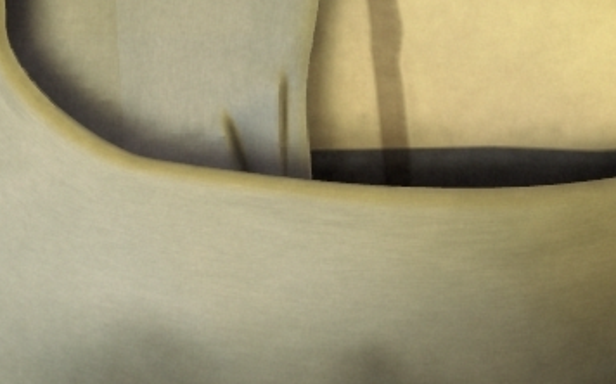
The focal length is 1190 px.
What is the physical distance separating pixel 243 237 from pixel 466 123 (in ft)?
0.273

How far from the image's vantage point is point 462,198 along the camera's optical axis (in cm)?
21.8

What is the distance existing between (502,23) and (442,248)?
0.247 ft

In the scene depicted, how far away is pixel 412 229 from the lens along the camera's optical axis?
0.219 metres

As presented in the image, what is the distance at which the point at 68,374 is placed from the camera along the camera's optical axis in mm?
262

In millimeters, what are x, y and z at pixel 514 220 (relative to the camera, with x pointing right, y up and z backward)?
(37, -5, -218)

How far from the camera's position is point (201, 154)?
266mm

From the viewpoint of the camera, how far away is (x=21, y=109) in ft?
0.765

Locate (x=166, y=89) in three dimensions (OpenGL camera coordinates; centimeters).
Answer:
(-3.1, 2.3, -26.2)

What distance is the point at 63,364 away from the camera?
26.1 cm

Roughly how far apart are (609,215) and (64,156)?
10.4cm

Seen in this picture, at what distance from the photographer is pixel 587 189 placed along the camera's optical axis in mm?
220

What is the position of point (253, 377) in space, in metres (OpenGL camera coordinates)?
(-0.011, -0.037, -0.241)

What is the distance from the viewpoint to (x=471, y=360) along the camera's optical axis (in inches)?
9.00

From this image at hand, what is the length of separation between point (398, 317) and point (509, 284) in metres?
0.021

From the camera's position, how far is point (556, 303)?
0.731ft
